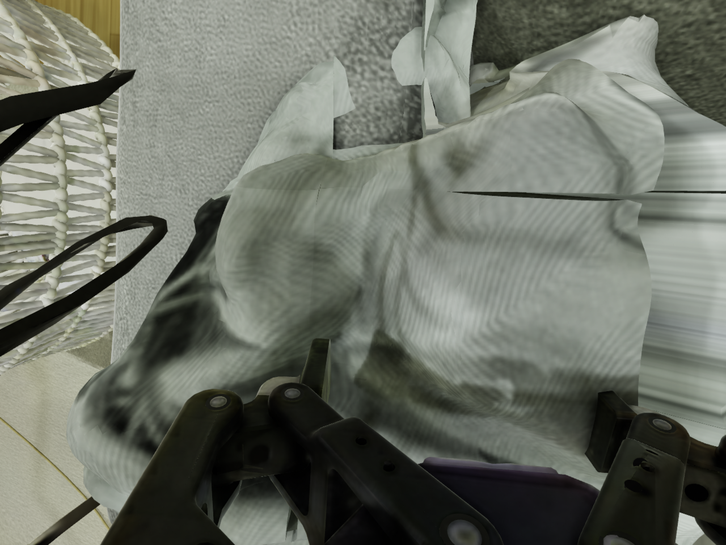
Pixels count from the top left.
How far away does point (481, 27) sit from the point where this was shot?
Maybe 29.9 cm.

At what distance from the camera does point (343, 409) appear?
It's roughly 15.8 cm from the lens.

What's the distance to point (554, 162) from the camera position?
Roughly 12.3 cm from the viewpoint.

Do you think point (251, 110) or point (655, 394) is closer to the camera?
That would be point (655, 394).

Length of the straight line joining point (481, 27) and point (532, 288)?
Just about 26.0 cm.

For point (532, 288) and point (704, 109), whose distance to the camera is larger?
That's point (704, 109).

